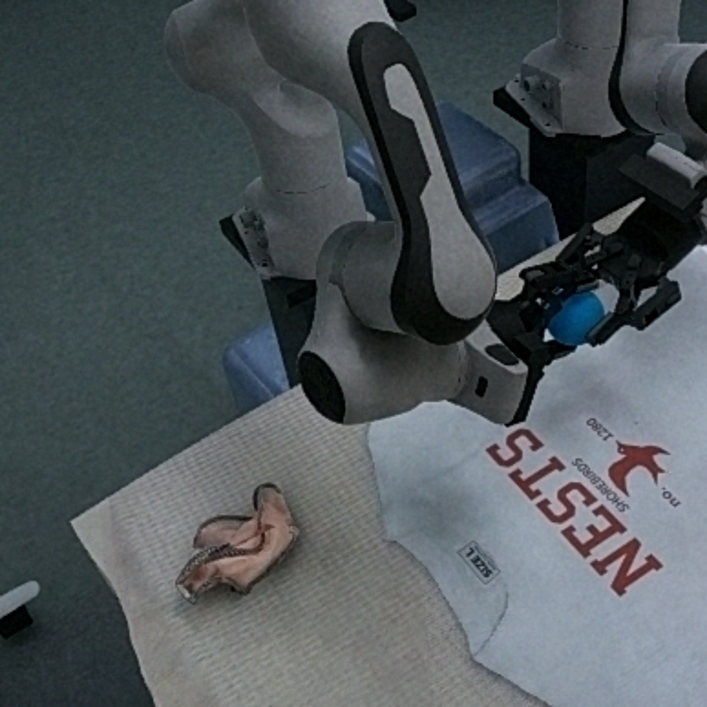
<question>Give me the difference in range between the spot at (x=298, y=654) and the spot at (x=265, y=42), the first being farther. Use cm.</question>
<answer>20.7 centimeters</answer>
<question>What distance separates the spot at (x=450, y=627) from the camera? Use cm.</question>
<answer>102.6 centimeters</answer>
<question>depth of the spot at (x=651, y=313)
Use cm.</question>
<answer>104.6 centimeters</answer>
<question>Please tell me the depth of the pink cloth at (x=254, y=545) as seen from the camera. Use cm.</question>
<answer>105.5 centimeters</answer>
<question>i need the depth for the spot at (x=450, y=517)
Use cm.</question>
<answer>111.1 centimeters</answer>
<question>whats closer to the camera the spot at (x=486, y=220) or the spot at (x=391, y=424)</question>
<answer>the spot at (x=391, y=424)</answer>
